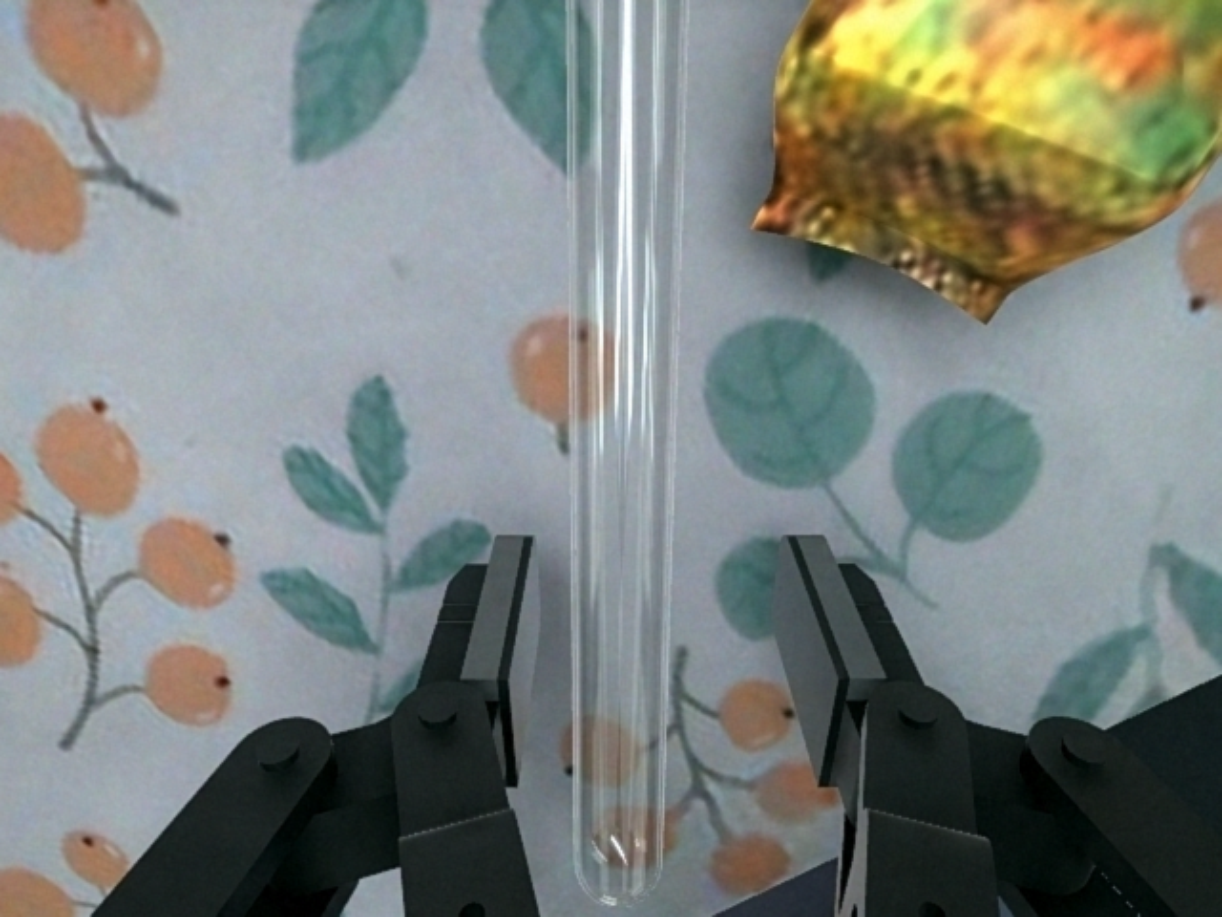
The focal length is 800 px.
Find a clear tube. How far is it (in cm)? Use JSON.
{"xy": [634, 216], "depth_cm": 12.8}
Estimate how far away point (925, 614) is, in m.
0.172
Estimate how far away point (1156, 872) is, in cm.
8.3
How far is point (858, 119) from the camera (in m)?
0.102
